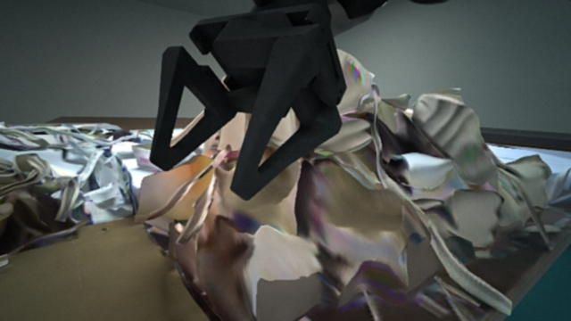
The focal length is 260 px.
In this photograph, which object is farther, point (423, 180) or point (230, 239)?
point (423, 180)

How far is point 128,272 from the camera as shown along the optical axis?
0.368 meters

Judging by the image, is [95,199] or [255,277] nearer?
[255,277]

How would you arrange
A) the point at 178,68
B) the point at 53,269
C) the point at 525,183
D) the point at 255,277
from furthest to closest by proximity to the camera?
the point at 525,183 → the point at 53,269 → the point at 255,277 → the point at 178,68

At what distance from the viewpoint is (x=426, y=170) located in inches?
16.92

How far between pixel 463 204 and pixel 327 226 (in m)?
0.269

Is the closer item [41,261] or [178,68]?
[178,68]

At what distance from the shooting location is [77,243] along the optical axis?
43.6 centimetres

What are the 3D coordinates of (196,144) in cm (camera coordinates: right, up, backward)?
(-6.4, 1.2, -19.0)

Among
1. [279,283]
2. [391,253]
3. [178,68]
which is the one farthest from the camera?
[391,253]

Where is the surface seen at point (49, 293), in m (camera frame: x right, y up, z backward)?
(-0.290, -0.164, -0.322)

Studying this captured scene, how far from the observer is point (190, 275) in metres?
0.332

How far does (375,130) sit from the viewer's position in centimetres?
42.4

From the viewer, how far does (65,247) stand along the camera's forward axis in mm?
424

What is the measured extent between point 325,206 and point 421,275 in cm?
19.4

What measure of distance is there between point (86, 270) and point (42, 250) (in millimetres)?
114

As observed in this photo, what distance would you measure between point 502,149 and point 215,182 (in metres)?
1.388

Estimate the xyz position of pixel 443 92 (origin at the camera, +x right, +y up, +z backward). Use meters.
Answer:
(0.283, 0.122, -0.467)

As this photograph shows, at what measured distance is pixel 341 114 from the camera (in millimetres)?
405

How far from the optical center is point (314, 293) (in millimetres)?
326

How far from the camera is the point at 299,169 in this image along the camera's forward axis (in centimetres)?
35.3

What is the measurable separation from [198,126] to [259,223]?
0.464 feet

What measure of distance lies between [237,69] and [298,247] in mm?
198
